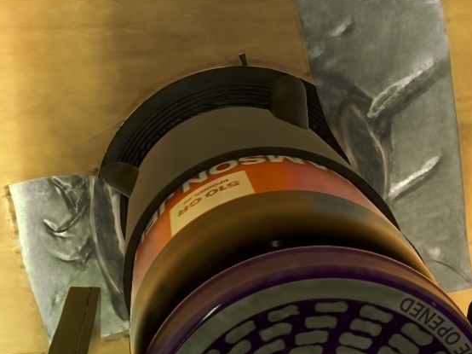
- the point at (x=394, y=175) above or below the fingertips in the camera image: above
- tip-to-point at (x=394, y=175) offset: 0.058m to the right, 0.012m up, 0.084m forward
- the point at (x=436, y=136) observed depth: 0.243m
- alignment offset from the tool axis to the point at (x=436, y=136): 0.072m to the right, 0.027m up
